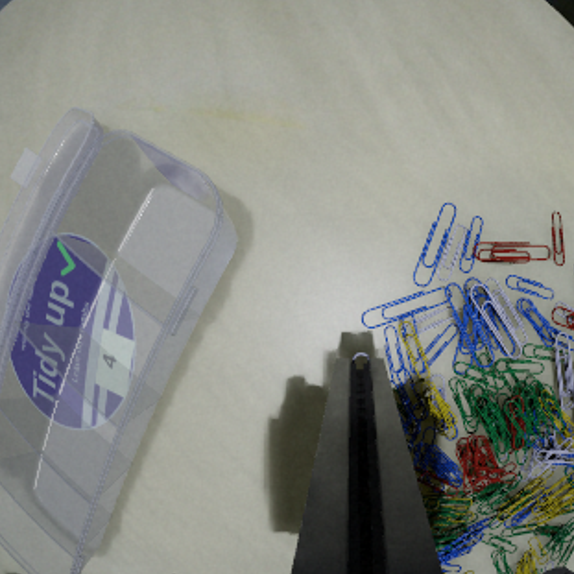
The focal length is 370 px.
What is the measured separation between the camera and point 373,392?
95 mm

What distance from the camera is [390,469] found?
6.8 cm

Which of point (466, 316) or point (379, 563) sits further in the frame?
point (466, 316)

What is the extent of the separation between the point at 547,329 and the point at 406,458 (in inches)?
5.67

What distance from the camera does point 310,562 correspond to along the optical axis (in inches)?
1.96

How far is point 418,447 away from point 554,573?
0.140m

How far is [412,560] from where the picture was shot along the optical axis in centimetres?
4.7

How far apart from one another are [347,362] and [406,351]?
0.075m

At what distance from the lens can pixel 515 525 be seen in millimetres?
157

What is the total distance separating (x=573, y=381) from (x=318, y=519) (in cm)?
17.6

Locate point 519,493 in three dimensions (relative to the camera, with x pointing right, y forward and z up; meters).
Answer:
(0.122, 0.155, -0.124)

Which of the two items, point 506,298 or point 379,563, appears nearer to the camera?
point 379,563

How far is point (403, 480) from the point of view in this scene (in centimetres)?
6.5

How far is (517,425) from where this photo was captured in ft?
0.492

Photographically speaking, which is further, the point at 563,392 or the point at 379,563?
the point at 563,392

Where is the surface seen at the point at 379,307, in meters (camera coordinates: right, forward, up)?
(0.046, 0.178, -0.011)

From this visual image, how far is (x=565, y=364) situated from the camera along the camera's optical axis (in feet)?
0.510
